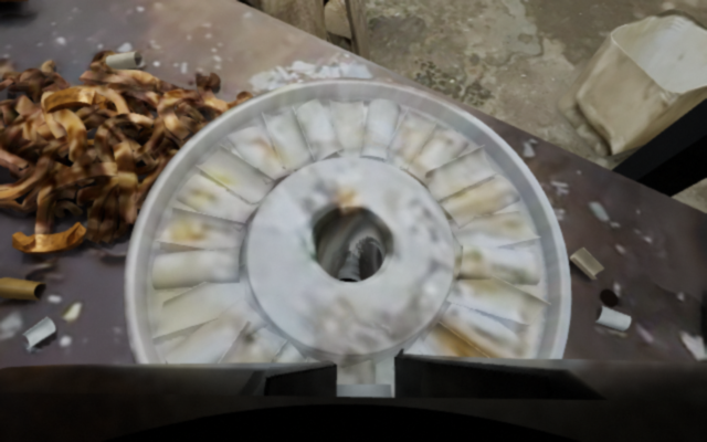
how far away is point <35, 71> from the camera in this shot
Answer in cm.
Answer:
21.8 centimeters.
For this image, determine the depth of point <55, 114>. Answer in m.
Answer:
0.190 meters.
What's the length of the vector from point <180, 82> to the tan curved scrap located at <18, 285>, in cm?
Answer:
14.9 centimeters.
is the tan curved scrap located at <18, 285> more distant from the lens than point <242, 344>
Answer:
Yes.
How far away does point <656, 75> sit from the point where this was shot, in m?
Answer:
1.081 meters.
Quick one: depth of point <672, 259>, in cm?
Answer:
20.3 centimeters.
